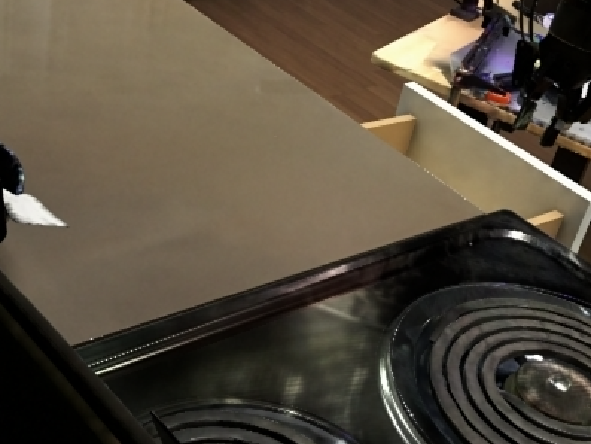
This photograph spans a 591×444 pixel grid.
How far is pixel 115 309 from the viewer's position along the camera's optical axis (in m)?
0.620

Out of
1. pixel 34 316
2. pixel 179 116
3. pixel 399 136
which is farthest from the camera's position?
pixel 399 136

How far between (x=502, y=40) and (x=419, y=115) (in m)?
0.714

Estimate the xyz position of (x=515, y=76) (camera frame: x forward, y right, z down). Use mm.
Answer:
(1125, 270, -178)

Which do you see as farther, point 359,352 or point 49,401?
point 359,352

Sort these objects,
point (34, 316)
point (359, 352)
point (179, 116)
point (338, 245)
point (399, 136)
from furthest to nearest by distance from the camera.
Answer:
point (399, 136) → point (179, 116) → point (338, 245) → point (359, 352) → point (34, 316)

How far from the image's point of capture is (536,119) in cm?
148.5

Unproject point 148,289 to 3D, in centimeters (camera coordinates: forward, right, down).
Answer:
(64.3, -10.0, 4.6)

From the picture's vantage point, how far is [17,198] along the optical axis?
23.76 inches

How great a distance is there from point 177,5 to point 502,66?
749mm

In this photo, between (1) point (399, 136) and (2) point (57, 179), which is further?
(1) point (399, 136)

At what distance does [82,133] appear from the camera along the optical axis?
80.7cm

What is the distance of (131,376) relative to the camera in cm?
57.4

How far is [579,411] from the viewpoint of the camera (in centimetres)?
60.2

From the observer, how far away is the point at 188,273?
667 mm

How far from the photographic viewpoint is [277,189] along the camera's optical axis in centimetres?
78.7

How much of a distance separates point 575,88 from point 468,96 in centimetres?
45.6

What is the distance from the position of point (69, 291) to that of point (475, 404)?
27.5cm

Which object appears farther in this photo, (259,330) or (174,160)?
(174,160)

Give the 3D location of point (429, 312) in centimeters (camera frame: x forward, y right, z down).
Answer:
(68.1, 9.8, 6.6)

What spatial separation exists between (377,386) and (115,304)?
0.180 metres

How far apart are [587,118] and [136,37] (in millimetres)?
523

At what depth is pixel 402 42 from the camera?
5.525ft
